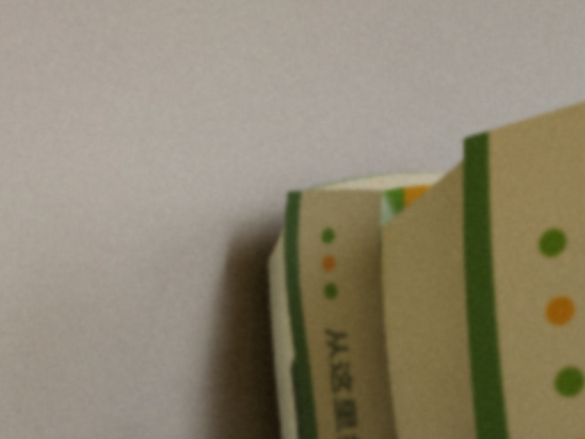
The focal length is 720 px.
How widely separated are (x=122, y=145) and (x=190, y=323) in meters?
0.06

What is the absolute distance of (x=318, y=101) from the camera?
250 mm

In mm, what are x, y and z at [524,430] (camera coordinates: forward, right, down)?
(101, 33, 30)

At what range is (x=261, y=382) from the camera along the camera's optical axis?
21.6 cm

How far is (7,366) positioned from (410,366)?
10.6 cm

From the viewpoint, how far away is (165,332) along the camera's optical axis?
20.9 centimetres

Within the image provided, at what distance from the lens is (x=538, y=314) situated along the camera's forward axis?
0.10 m

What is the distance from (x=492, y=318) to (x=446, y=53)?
7.70 inches

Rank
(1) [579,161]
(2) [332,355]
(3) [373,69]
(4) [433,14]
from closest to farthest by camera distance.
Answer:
(1) [579,161] → (2) [332,355] → (3) [373,69] → (4) [433,14]

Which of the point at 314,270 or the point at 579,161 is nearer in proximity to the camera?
the point at 579,161

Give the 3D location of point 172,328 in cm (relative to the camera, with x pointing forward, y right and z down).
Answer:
(21.0, -3.2, 2.9)

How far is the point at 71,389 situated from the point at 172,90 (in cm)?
9.0

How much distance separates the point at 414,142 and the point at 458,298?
5.89 inches

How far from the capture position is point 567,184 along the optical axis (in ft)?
0.34

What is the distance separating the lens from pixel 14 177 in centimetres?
20.4

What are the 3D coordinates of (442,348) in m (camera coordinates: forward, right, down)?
(0.124, 0.026, 0.022)

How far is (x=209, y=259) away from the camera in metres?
0.22

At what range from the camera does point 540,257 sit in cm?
10.4

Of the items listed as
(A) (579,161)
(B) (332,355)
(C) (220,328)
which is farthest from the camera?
(C) (220,328)

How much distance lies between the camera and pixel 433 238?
13.0 cm

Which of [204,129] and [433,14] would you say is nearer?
[204,129]

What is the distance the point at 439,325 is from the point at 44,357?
0.11 metres
